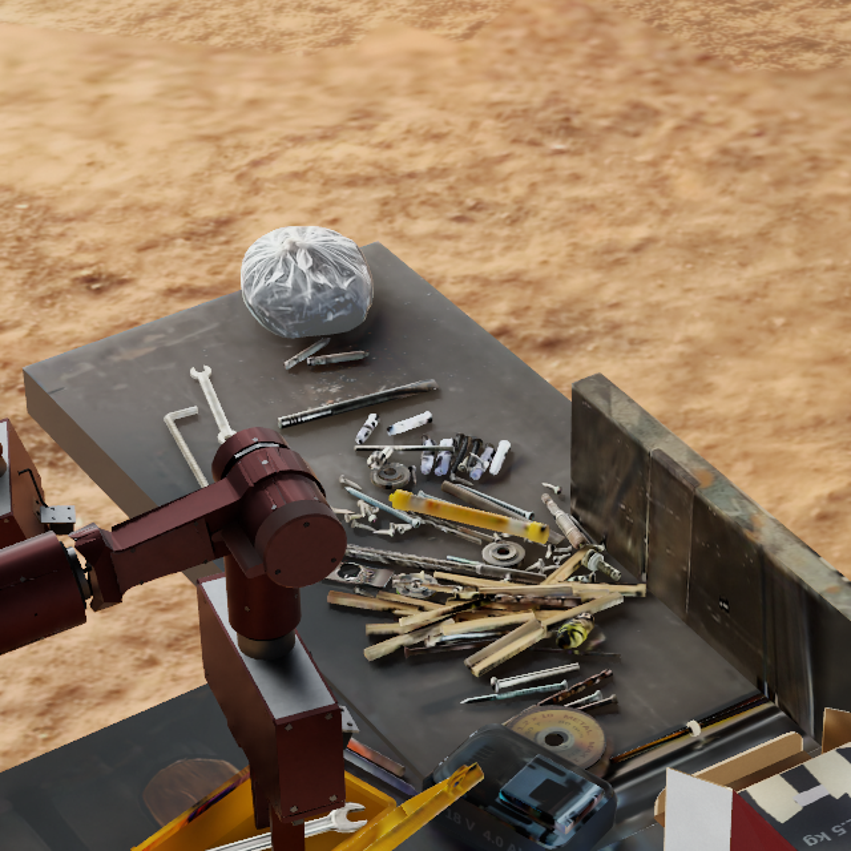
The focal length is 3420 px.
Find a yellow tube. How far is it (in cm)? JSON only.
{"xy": [415, 505], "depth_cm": 261.4}
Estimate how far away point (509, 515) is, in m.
2.614
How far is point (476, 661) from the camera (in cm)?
247.1
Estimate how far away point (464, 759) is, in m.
2.339
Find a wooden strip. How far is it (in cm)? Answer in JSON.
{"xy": [487, 649], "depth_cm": 247.9}
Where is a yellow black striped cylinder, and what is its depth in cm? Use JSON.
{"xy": [585, 624], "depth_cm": 249.3}
